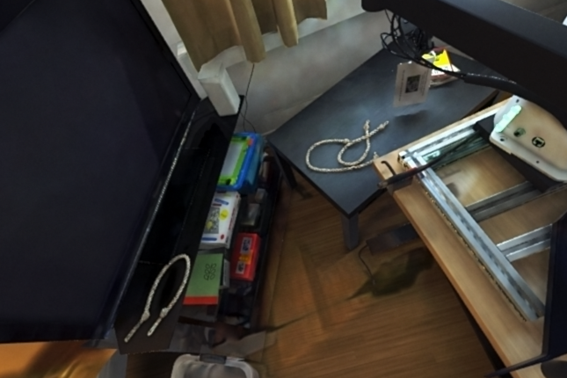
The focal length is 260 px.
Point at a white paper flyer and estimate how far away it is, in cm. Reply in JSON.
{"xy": [411, 82], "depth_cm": 99.0}
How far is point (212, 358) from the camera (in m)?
1.008
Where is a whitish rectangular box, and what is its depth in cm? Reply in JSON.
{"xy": [225, 96], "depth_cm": 112.1}
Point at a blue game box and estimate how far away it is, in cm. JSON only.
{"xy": [250, 174], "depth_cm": 123.5}
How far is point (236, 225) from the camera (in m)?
1.218
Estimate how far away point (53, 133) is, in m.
0.622
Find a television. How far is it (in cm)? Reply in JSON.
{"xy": [98, 117], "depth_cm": 73.3}
